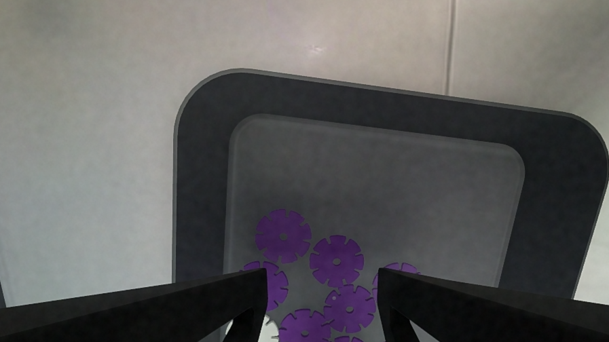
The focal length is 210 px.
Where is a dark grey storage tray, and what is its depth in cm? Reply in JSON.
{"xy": [456, 222], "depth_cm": 12.7}
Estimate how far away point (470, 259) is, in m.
0.130
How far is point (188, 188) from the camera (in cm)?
9.1
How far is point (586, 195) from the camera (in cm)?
9.7
